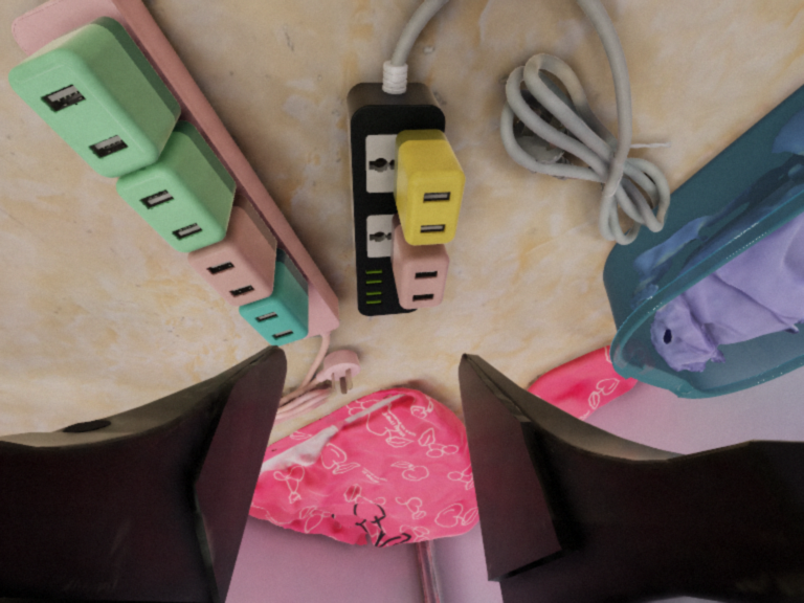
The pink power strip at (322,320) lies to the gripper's left.
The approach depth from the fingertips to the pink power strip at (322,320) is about 0.108 m.
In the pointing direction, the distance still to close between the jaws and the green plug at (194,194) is 0.061 m.
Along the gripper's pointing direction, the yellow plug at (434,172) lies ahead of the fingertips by 0.075 m.
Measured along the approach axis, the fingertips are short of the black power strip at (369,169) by 0.115 m.
